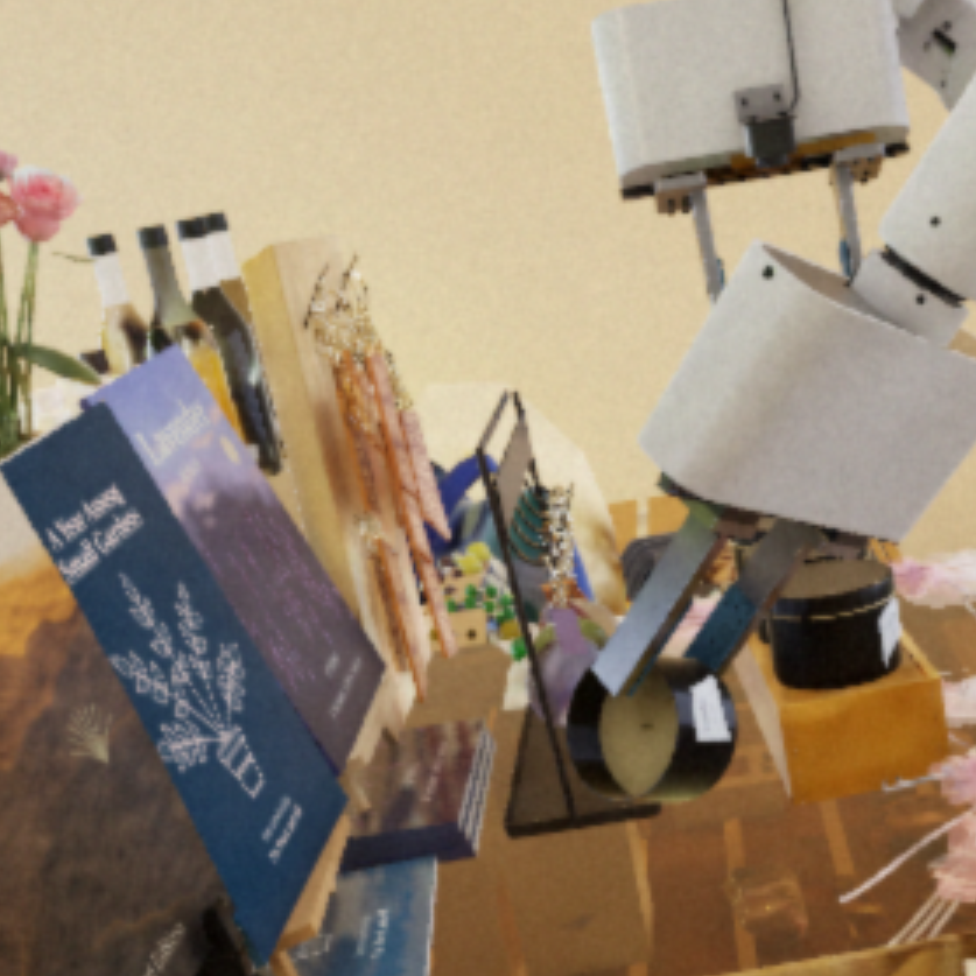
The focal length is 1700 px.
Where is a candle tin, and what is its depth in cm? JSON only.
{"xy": [690, 736], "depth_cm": 70.6}
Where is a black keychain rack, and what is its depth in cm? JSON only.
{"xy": [550, 802], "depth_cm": 86.3}
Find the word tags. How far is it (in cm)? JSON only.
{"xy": [400, 453], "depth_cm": 94.6}
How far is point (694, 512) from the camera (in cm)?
66.3
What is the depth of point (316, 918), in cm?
68.4
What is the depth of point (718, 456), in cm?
62.7
